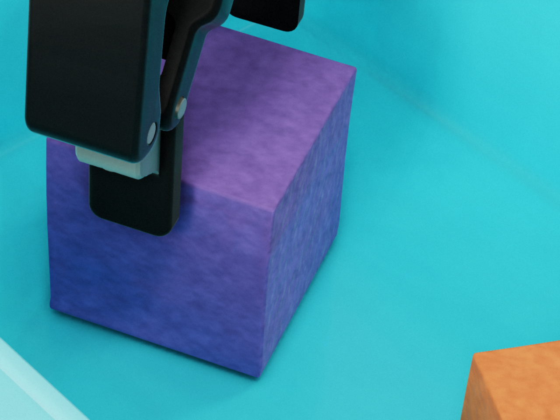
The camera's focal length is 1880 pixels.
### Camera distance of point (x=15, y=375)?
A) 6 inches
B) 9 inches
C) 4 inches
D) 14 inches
D) 14 inches

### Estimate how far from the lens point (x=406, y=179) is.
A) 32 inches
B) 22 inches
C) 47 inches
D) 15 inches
B) 22 inches

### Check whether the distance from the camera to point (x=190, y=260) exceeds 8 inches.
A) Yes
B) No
A) Yes

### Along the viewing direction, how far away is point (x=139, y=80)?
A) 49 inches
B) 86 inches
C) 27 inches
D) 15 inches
D) 15 inches

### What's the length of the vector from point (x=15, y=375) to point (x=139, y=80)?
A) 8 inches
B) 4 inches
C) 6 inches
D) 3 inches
D) 3 inches

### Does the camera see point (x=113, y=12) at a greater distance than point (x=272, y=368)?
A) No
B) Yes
A) No

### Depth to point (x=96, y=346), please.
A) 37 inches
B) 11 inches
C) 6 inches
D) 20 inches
D) 20 inches

